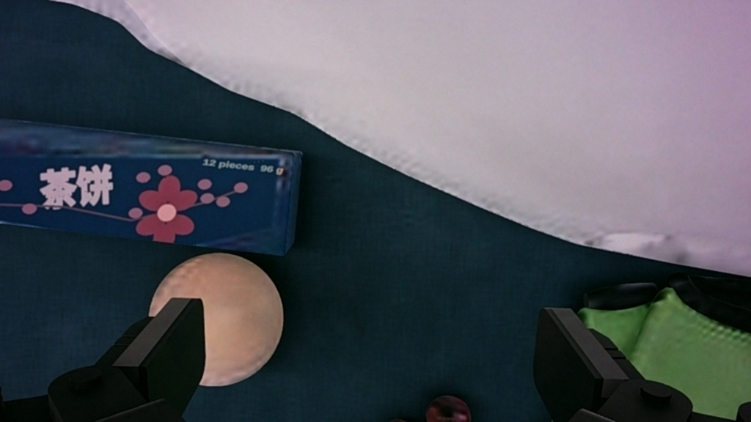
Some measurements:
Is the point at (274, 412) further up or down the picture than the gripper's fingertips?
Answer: Down.
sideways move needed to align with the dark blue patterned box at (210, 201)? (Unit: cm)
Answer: Left 7.5 centimeters.
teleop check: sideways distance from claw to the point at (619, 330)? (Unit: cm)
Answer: Right 12.6 centimeters.
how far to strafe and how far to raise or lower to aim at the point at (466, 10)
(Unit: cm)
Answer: Right 4.8 centimeters / up 9.6 centimeters.
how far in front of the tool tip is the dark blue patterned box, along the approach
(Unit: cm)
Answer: Approximately 11.9 centimeters.
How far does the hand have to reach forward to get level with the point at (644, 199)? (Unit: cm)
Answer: Approximately 15.1 centimeters.
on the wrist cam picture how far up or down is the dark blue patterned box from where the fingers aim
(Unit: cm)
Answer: Up 0.8 centimeters.
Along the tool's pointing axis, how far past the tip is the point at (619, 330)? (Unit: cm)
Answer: Approximately 12.8 centimeters.
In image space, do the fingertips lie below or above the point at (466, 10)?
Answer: Below.
